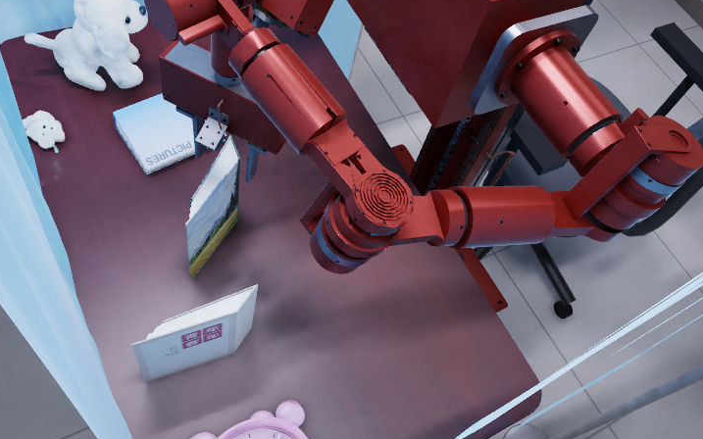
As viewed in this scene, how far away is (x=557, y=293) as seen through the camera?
1.901 metres

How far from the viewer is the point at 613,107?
725 millimetres

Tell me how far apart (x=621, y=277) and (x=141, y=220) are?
1608mm

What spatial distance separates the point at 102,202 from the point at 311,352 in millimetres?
430

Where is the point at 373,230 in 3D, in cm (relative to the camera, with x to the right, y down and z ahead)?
(2.0, 1.0, 57.3)

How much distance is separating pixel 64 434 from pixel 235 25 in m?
1.323

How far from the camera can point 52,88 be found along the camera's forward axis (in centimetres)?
115.1

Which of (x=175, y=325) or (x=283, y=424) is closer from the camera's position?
(x=175, y=325)

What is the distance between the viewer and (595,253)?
6.866ft

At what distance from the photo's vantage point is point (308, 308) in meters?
1.017

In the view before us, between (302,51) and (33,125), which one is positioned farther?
(302,51)

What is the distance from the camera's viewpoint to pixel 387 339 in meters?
1.013

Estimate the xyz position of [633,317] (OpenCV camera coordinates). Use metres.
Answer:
(0.897, 0.310, 1.991)

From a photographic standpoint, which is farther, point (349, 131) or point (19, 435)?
point (19, 435)

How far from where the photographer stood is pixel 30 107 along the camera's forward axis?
112.2 centimetres

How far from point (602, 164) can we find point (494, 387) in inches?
18.14

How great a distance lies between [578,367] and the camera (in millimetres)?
1866
